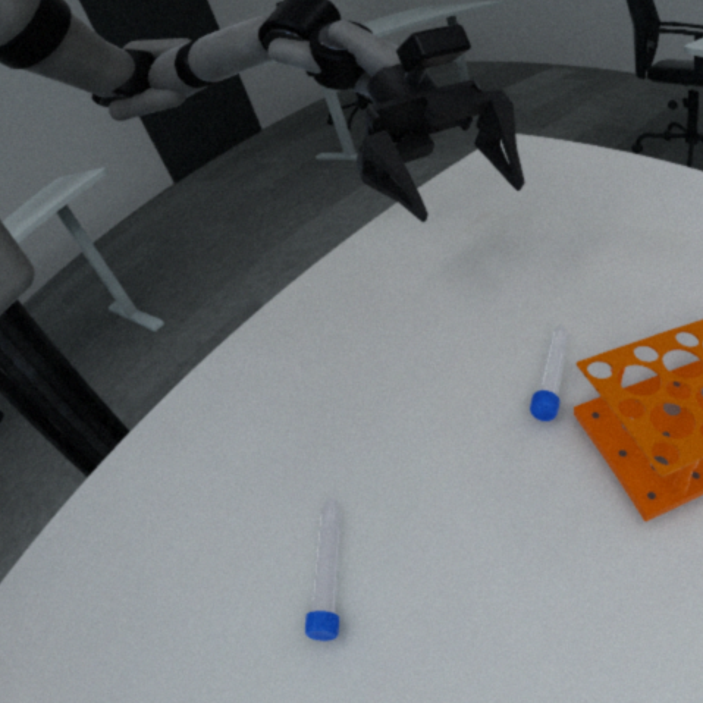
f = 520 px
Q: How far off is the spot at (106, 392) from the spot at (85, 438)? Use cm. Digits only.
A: 145.4
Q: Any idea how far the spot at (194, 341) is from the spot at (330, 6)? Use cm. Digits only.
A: 174.8
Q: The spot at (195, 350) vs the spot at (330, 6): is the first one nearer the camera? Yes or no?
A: no
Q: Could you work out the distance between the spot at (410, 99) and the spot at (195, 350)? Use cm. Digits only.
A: 174.1
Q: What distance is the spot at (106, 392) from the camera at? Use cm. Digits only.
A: 203.2
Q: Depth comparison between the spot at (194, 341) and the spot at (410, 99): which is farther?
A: spot at (194, 341)
